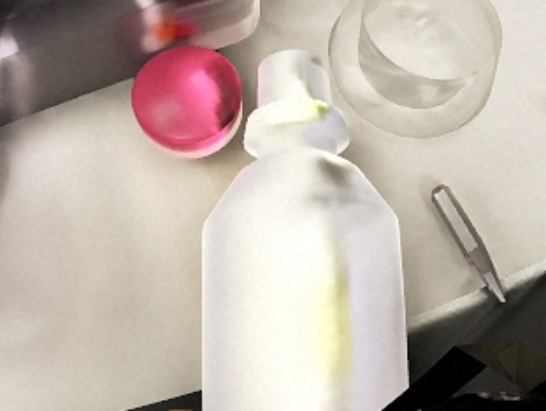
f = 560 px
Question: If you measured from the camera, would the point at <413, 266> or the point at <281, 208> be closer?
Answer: point at <281, 208>

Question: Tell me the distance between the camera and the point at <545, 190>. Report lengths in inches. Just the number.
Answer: 4.4

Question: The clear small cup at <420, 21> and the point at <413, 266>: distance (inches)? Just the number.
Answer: 2.2

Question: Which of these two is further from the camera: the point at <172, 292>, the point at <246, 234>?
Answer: point at <172, 292>

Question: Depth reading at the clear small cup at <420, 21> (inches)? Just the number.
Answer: 4.7

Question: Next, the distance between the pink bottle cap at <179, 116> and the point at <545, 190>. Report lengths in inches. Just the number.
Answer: 3.1

